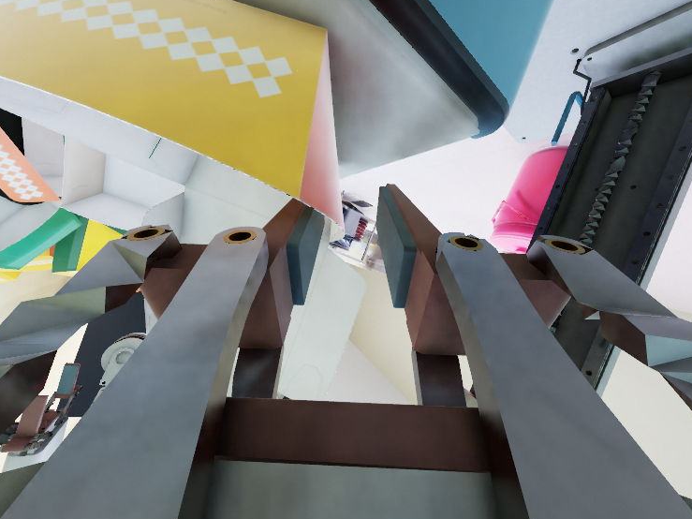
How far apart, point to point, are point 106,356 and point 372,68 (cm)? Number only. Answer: 62.6
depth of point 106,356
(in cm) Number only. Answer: 42.6
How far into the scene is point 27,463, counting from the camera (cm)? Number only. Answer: 37.0
